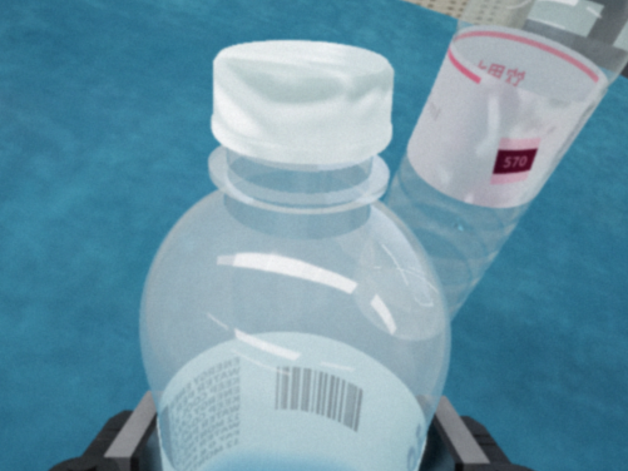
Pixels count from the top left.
Say the depth of pixel (446, 194).
A: 50.6cm
B: 26.3cm
Answer: B
Quick one: how much further out is pixel (530, 173) than pixel (455, 429)?
A: 19.6cm
B: 12.8cm
C: 8.3cm
D: 5.4cm
Answer: B
Pixel (156, 449) is how far from the camera?
A: 12.4cm
B: 19.8cm
Answer: A
Pixel (465, 128) is how far from the camera?
A: 47.9cm
B: 12.7cm
C: 24.7cm
D: 6.5cm
Answer: C
